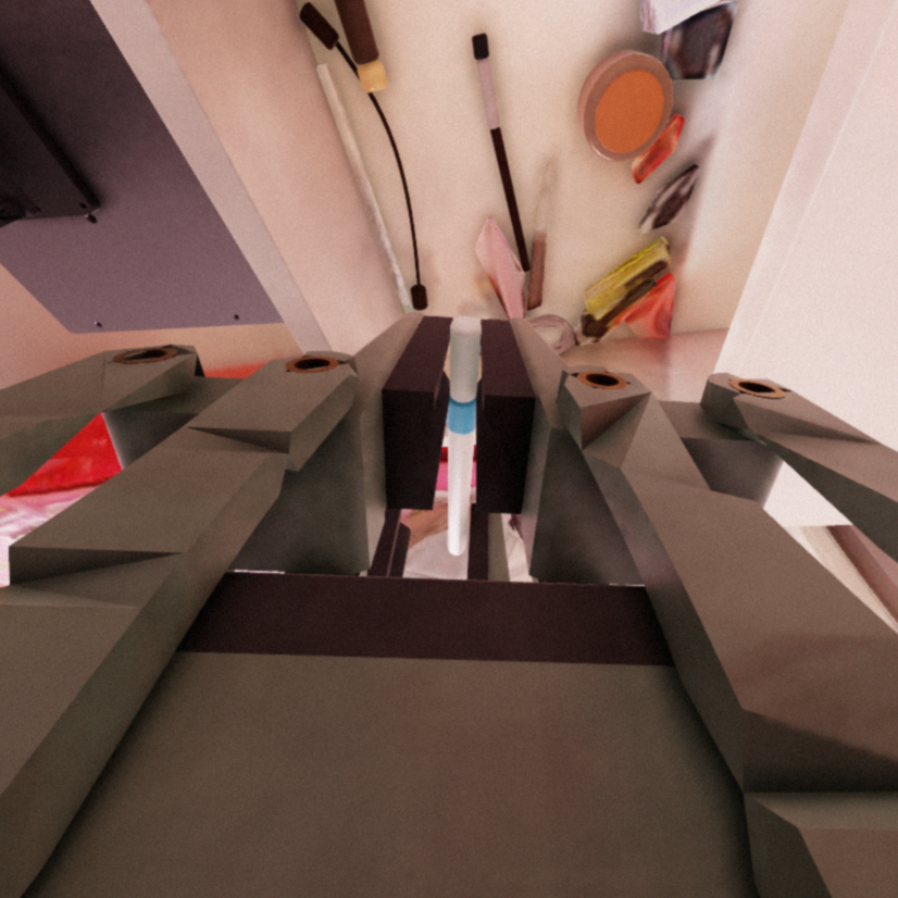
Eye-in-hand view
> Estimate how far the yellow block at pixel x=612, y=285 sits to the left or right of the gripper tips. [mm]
Looks like 100mm to the right.
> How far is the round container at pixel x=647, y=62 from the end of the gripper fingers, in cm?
approx 18cm
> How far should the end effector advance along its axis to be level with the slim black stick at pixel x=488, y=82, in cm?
15cm forward.
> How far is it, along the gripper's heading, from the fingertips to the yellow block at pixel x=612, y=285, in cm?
The yellow block at pixel x=612, y=285 is 18cm ahead.
